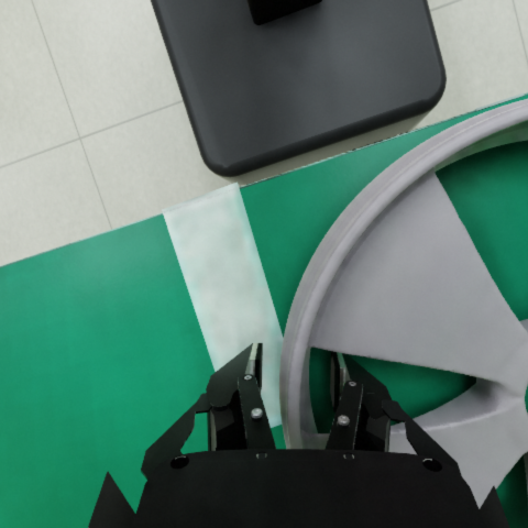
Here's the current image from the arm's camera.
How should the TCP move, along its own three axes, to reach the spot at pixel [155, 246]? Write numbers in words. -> Nine centimetres left, seven centimetres up, two centimetres forward.
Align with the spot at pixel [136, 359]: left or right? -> Left.
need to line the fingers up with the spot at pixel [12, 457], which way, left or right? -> Left.
